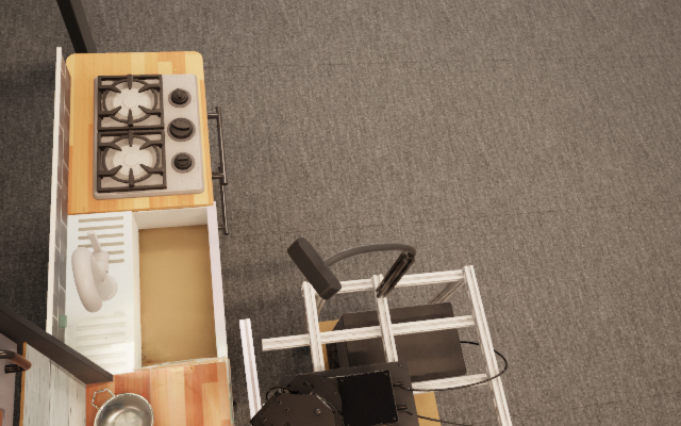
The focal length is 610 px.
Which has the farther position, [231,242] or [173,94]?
[231,242]

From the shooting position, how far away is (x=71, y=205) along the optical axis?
1.194 metres

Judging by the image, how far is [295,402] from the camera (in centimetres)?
70.0

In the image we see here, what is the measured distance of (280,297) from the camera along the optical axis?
1.719 meters

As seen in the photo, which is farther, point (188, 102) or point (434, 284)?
point (434, 284)

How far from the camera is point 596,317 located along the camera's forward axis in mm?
1845

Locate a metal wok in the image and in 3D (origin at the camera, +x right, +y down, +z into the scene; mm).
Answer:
(113, 414), at (-390, 346, 1050)

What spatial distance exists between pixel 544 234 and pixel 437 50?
2.466 feet

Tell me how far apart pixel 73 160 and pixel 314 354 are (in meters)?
0.619

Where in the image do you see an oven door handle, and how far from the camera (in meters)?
(216, 115), 1.389 meters

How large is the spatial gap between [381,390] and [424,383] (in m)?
0.163

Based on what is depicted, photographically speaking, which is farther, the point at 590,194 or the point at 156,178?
the point at 590,194

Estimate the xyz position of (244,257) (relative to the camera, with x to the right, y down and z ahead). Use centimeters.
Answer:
(-27.6, 12.6, 175.0)

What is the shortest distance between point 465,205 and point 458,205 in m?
0.025

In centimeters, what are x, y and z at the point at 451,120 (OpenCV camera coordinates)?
(37.5, -31.0, 206.0)

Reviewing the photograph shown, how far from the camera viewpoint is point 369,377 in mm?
1052

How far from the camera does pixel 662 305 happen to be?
1.898 m

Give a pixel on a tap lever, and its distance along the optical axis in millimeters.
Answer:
(103, 257), 1106 millimeters

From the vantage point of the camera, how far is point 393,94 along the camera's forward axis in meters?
2.067

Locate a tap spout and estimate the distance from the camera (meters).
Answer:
(87, 291), 0.923 meters

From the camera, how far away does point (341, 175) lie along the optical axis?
190.9cm
